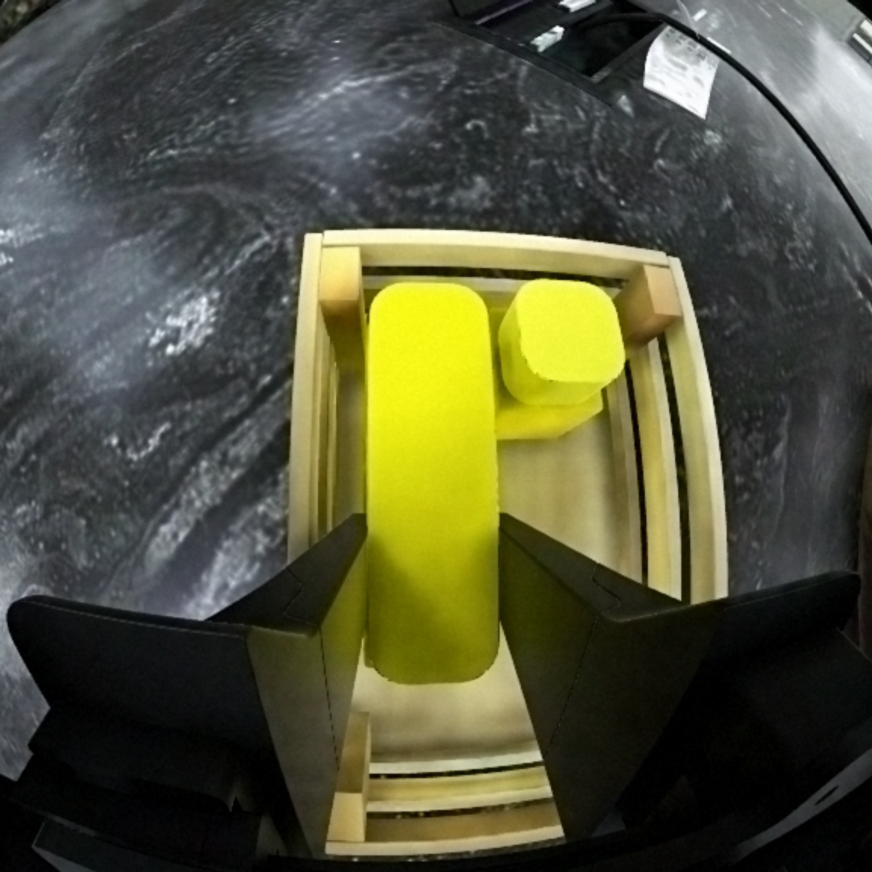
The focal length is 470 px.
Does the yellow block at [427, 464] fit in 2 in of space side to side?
yes
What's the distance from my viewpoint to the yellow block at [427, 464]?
3.9 in
